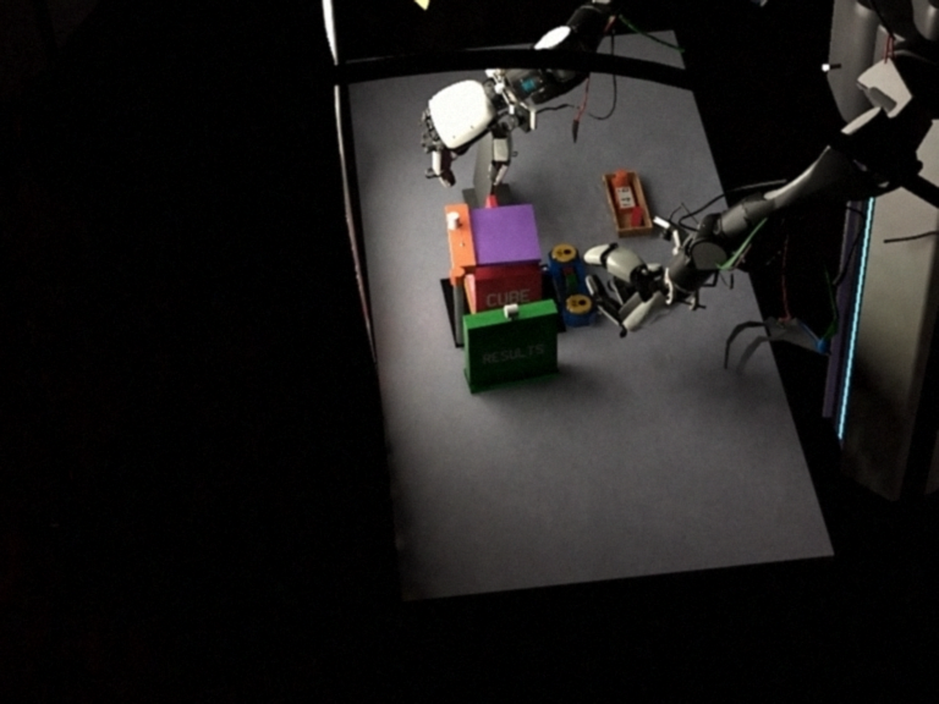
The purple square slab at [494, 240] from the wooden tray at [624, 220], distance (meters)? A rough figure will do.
0.3
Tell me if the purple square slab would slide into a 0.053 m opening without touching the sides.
no
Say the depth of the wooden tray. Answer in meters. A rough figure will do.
3.1
